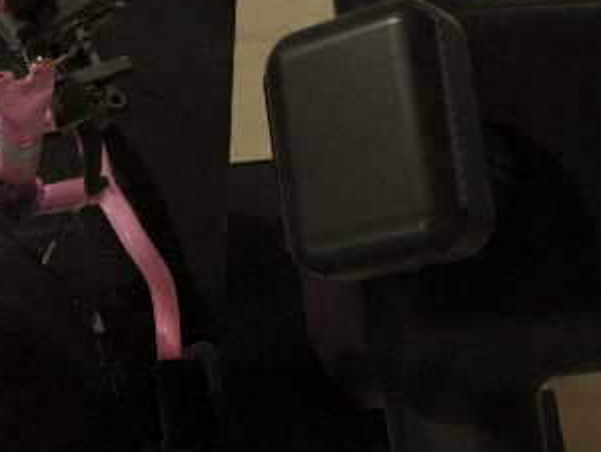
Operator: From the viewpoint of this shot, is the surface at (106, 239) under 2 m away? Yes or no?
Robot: yes
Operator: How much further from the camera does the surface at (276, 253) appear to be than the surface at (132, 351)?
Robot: The gap is 0.55 m.
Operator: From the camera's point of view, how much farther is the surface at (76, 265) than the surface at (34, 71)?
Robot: The gap is 0.58 m.
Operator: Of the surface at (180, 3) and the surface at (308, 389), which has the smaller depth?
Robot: The surface at (180, 3) is closest.
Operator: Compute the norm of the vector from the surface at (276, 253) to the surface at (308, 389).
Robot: About 0.19 m apart.
